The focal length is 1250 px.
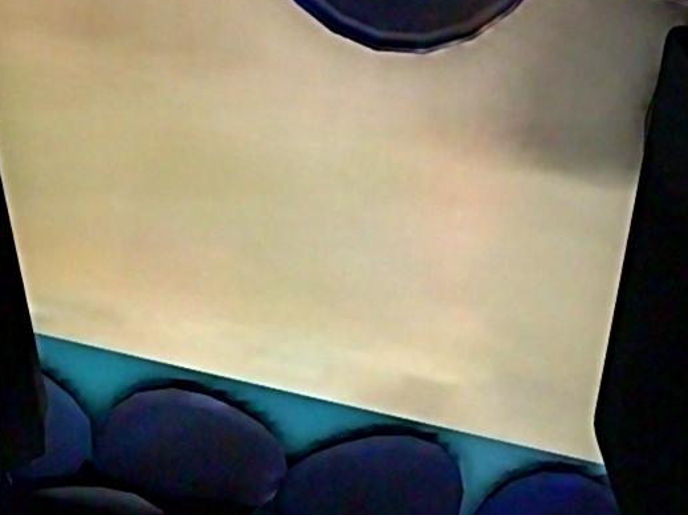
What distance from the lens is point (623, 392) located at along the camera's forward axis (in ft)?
0.218

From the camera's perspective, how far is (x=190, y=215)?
11.0 centimetres

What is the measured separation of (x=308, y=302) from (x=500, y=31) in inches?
1.23

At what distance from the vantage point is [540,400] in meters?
0.124

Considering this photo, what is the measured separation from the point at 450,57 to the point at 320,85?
1.1 centimetres

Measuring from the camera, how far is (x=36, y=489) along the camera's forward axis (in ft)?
0.417

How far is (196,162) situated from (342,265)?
0.055 ft

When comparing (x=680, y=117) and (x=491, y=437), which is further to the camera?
(x=491, y=437)

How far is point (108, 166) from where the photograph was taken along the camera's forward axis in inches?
4.21

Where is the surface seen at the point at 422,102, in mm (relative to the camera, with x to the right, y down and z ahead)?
(7, -13, 105)

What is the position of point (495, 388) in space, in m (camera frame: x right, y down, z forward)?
(0.015, 0.013, 0.123)

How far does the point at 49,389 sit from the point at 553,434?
0.164 feet

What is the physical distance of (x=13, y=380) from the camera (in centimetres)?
6.6

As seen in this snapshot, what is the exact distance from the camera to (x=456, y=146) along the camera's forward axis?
107 millimetres

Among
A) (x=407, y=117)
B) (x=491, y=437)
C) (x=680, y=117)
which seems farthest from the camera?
(x=491, y=437)

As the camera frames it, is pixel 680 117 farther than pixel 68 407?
No

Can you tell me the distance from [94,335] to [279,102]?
0.030m

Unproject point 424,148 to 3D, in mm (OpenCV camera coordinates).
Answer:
(7, -9, 107)

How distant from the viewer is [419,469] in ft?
0.427

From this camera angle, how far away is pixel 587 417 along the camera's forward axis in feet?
0.412

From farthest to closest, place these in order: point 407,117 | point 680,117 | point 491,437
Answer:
point 491,437 > point 407,117 > point 680,117

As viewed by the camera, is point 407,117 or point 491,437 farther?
point 491,437
